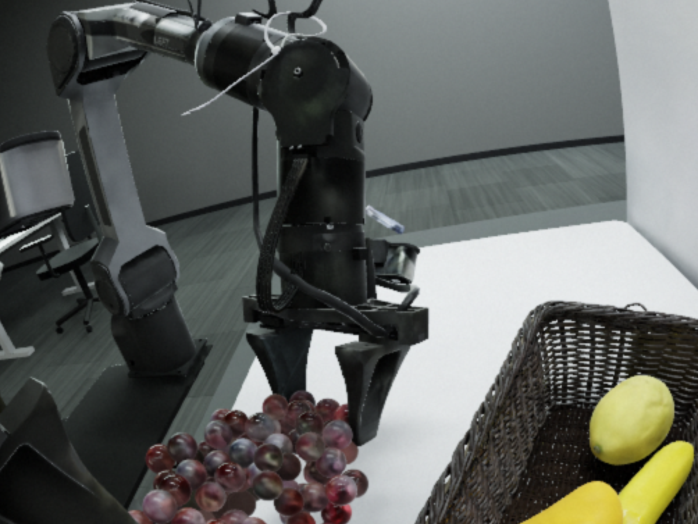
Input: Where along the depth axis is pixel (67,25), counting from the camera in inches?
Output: Approx. 12.4 inches
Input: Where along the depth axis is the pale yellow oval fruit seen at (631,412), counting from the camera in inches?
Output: Approx. 10.8 inches
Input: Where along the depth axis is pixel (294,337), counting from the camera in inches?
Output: Approx. 12.8 inches
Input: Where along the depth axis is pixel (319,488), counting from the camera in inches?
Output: Approx. 9.7 inches
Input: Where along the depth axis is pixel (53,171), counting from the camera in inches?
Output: Approx. 5.0 inches
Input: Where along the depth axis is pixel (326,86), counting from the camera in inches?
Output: Approx. 10.0 inches
